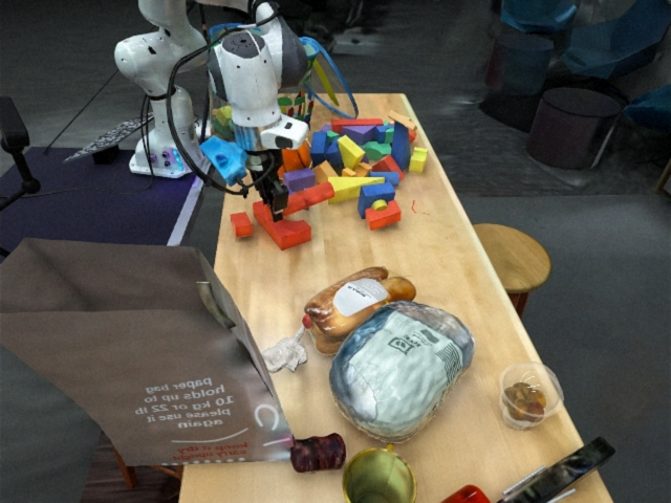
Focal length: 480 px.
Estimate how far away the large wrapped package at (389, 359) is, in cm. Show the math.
Real size: about 17.5 cm
Edges: (351, 331), (445, 401)
Size in pixels = sqrt((445 - 351)^2 + (401 - 331)^2) = 117 px
Depth = focal length * real size / size in pixels = 480 * 17.5 / 117 = 71.8 cm
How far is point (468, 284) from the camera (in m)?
0.991
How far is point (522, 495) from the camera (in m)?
0.637
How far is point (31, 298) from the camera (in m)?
0.521
